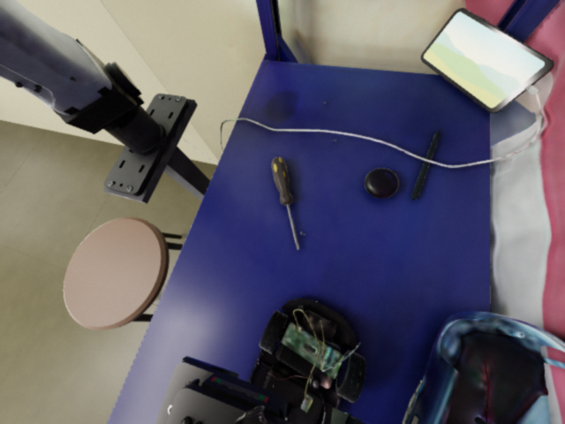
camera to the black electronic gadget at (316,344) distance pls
219 millimetres

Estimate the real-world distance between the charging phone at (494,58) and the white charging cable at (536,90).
71 millimetres

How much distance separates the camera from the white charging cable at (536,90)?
287 millimetres

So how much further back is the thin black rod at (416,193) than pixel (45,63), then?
125 millimetres

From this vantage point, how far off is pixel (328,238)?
300 millimetres

